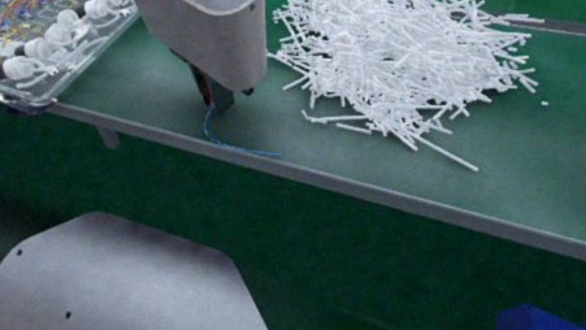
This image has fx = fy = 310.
farther item, the clear tray at (x=77, y=51) vs point (x=552, y=7): point (x=552, y=7)
depth reading for point (x=572, y=11): 618 millimetres
lens-to-point (x=177, y=33) distance: 242 millimetres
closer to viewer point (x=9, y=103) vs point (x=122, y=235): point (x=9, y=103)
line length point (x=572, y=11) to point (x=552, y=7): 26 millimetres
measured depth of point (x=229, y=73): 240 millimetres
point (x=473, y=51) z-depth: 417 millimetres
d(the clear tray at (x=77, y=51), point (x=122, y=235)): 436 millimetres
